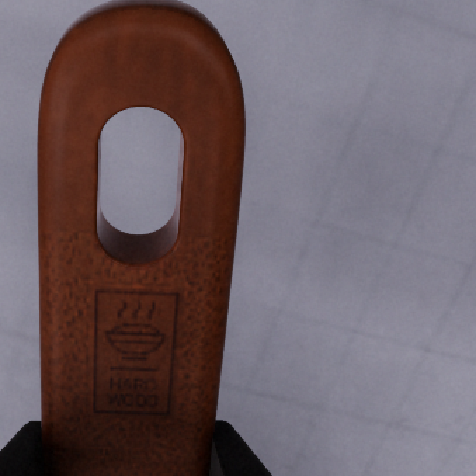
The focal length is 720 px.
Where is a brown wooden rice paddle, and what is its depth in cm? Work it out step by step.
Location: (145, 329)
Endpoints: (39, 285), (231, 285)
Apparent size = 231 - 39 = 192 px
Actual size: about 2.5 cm
Depth = focal length * actual size / apparent size = 720 * 2.5 / 192 = 9.4 cm
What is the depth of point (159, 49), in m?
0.079
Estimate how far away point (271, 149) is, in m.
0.157
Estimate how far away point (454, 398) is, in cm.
18.3
